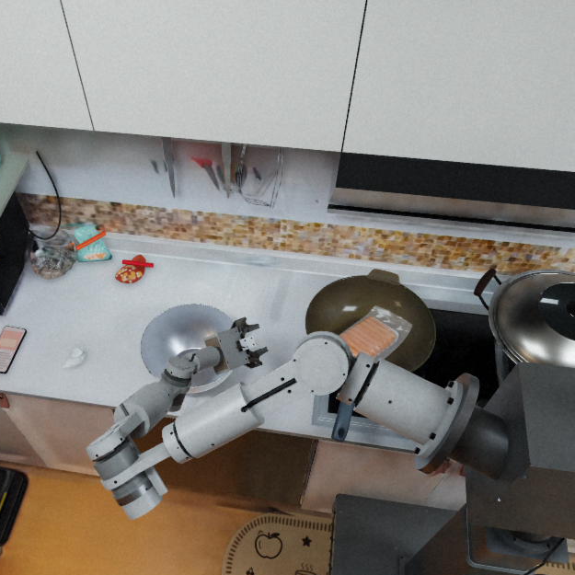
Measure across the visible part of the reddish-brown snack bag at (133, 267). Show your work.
Physical size ≈ 12.2 cm
Edge pixels: (118, 281), (144, 257)
Size in pixels = √((144 - 118)² + (281 - 257)²) = 35 px
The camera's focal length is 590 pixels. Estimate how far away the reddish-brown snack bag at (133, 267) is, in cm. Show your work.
Depth = focal length · physical size / size in pixels = 590 · 12.2 / 35 = 205.7 cm
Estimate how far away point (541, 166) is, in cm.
105.2
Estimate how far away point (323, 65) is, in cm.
96.6
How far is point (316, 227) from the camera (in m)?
1.781
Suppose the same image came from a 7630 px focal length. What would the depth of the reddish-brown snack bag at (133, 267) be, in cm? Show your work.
Depth = focal length · physical size / size in pixels = 7630 · 12.2 / 35 = 2659.6 cm
